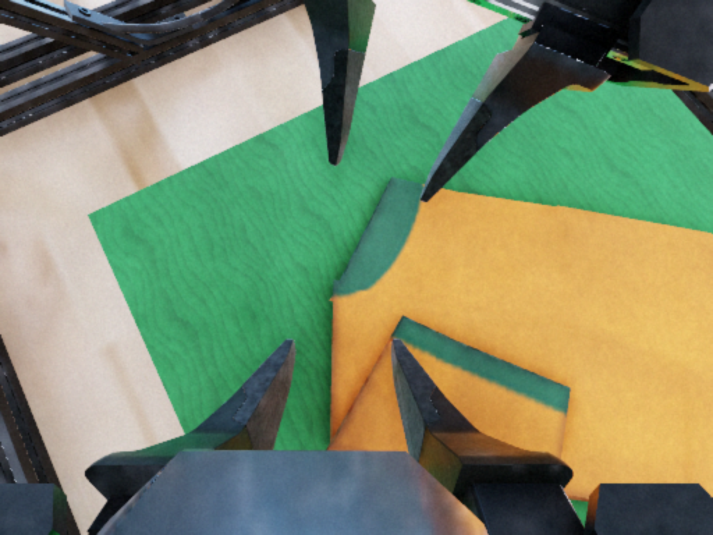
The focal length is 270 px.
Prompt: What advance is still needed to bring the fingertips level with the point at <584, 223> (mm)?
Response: Roughly 65 millimetres.

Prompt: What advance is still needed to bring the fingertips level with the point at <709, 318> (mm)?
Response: Roughly 27 millimetres.

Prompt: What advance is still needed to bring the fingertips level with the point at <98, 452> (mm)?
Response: Roughly 18 millimetres.

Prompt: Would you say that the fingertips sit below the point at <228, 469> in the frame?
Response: No.

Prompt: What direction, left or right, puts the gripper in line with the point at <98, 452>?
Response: Left.

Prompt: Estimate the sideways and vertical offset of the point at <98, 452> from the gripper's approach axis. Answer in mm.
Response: The in-plane displacement from the gripper axis to the point at <98, 452> amounts to 205 millimetres left and 135 millimetres down.

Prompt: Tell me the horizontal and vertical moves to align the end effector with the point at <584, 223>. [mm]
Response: 154 millimetres right and 44 millimetres up should do it.

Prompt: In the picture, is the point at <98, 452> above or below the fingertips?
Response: In the picture, the point at <98, 452> is below the fingertips.

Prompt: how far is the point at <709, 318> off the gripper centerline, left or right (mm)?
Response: 223 millimetres right, approximately.

